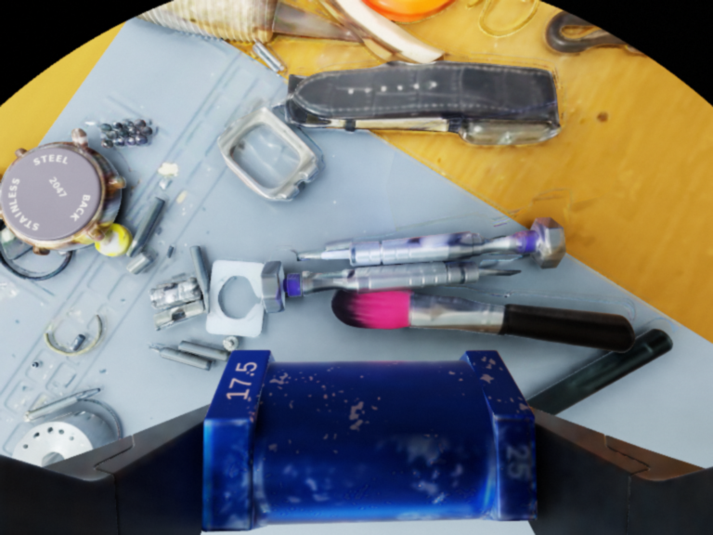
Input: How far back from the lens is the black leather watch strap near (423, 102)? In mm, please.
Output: 154
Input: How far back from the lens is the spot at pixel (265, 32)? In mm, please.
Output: 158
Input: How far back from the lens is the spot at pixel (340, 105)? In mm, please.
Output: 155
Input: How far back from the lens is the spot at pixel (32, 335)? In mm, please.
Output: 158
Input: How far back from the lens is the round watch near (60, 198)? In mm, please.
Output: 147
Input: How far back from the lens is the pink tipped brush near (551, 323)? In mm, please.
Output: 148
